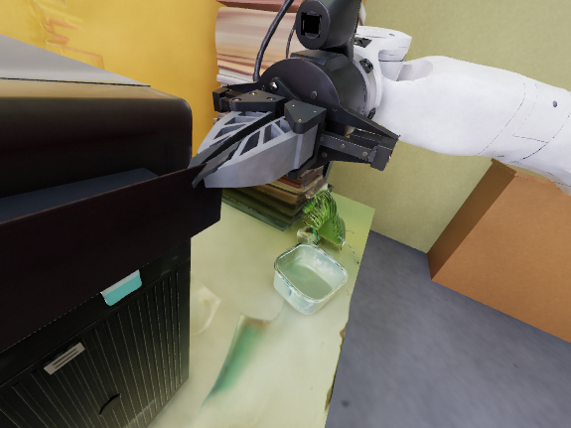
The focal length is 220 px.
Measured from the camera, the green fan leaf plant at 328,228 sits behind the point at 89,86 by 52.4 centimetres.
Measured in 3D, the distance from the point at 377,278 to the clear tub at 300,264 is 140.2 centimetres.
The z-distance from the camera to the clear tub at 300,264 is 58.6 centimetres.
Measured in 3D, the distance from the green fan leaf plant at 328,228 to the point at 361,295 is 114.4 centimetres.
